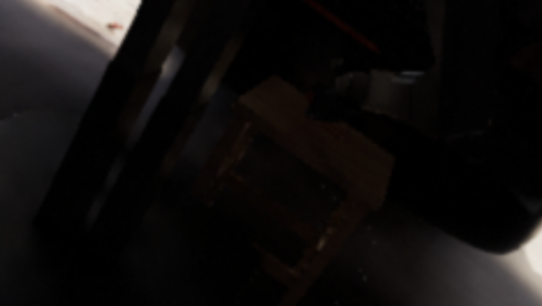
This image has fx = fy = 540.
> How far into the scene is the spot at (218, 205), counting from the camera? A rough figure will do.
The depth is 1.8 m.
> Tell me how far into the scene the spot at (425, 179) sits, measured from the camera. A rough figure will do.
It's about 1.6 m away.
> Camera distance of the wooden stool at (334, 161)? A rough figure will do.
That's 1.2 m.
